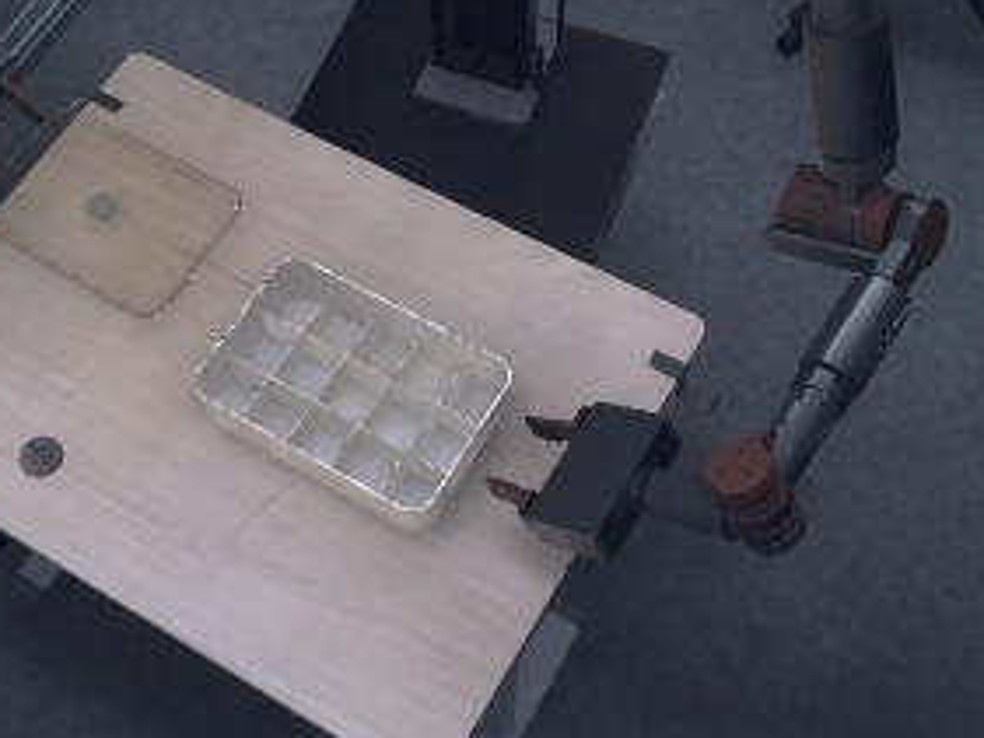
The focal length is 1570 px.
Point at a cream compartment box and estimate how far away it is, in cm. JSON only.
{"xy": [299, 393], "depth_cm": 167.8}
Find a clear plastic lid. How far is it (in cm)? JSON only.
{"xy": [148, 208], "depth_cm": 186.3}
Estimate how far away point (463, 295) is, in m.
1.782
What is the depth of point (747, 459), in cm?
129.9
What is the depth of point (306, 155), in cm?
189.8
